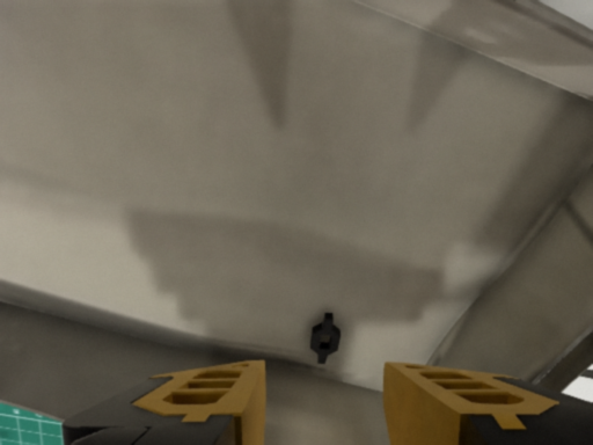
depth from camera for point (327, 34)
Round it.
The depth is 0.11 m.
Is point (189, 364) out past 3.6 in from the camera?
yes
